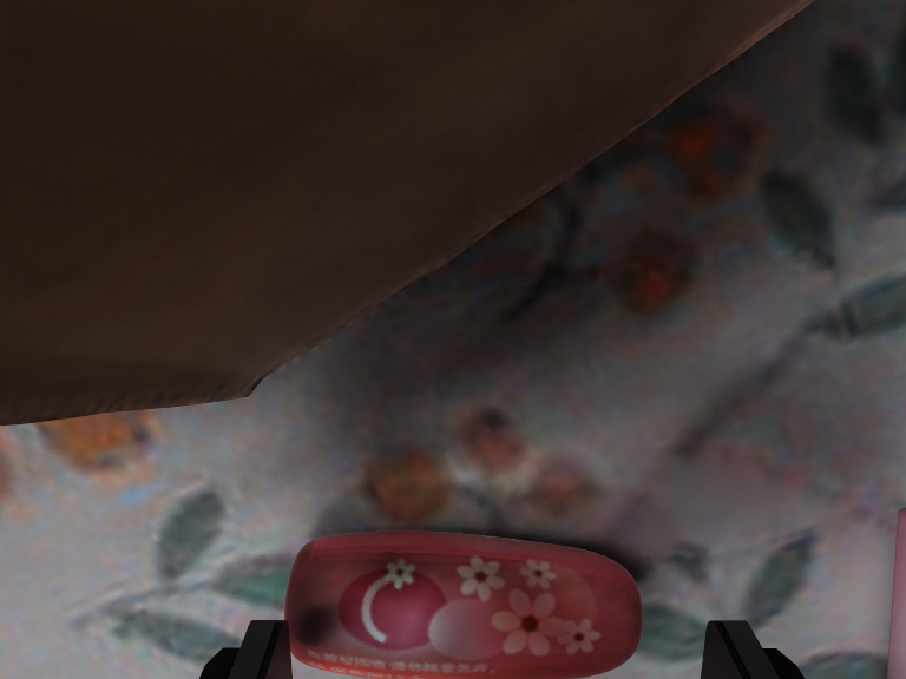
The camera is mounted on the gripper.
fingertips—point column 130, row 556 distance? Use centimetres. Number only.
9.7
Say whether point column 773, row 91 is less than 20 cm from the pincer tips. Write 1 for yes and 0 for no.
1
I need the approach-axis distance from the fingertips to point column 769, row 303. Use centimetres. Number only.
3.4
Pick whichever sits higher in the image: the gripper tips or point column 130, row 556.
point column 130, row 556
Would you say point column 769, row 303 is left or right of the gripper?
right
